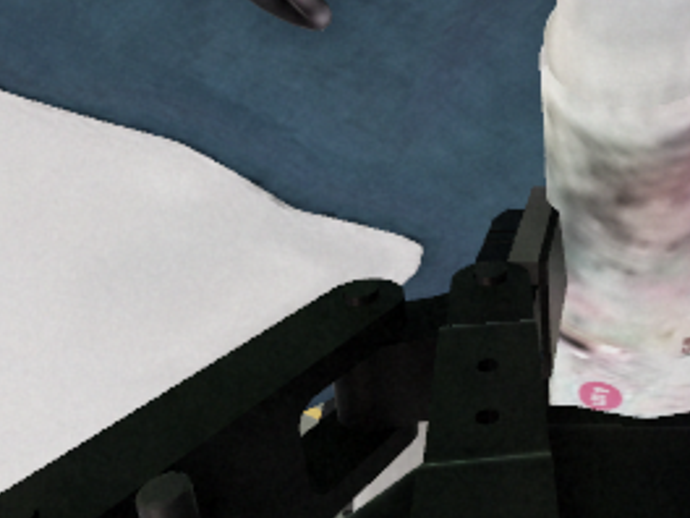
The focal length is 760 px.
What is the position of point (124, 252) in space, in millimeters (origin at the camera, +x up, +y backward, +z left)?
(5, -331, 75)

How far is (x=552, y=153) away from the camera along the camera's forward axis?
0.405ft

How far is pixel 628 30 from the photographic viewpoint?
9.3cm

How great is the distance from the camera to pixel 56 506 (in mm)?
90

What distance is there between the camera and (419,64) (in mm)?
222

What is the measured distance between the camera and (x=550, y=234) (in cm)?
12.8

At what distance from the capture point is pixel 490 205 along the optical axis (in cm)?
26.4

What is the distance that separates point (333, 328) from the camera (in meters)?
0.111

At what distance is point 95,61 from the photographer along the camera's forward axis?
25.7 cm

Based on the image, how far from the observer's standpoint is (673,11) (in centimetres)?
9.0

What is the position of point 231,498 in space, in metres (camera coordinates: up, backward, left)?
(-0.026, -0.099, 0.010)

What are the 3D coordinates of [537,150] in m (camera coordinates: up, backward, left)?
(0.035, -0.237, -0.062)
